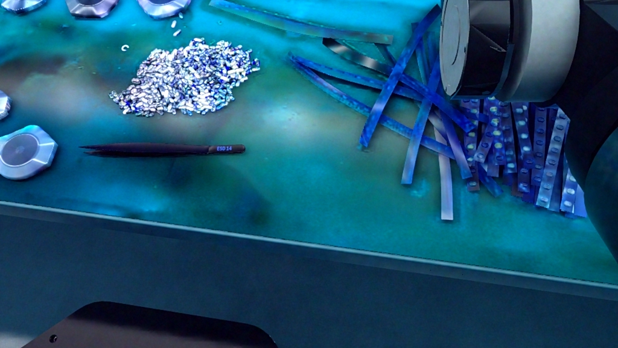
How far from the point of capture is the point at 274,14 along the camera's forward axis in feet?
1.556

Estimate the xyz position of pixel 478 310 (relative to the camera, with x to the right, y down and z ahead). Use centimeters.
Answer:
(37.6, 30.2, 107.0)

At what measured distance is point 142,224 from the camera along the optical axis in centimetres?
38.6

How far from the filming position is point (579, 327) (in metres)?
1.042

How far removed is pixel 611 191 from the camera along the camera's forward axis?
16.5 cm

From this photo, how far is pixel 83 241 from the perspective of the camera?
3.929ft

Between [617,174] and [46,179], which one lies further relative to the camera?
[46,179]

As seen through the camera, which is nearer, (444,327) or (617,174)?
(617,174)

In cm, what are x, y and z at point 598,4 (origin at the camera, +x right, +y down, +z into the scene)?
(14.8, -8.7, 24.7)

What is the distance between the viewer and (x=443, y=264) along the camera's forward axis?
35.6 cm

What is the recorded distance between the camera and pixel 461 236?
1.197ft

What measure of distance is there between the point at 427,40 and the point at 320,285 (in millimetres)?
774

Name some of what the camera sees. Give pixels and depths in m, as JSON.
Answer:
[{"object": "dark blue strip", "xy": [483, 176], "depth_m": 0.383}, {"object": "long thin strip", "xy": [246, 13], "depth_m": 0.474}, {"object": "black tweezers", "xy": [125, 148], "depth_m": 0.404}]

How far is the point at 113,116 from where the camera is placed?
0.432m

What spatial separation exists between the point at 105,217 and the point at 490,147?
12.49 inches

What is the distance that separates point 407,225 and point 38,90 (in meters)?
0.358

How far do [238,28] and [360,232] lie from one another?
0.237 meters

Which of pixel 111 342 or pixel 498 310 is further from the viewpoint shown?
pixel 498 310
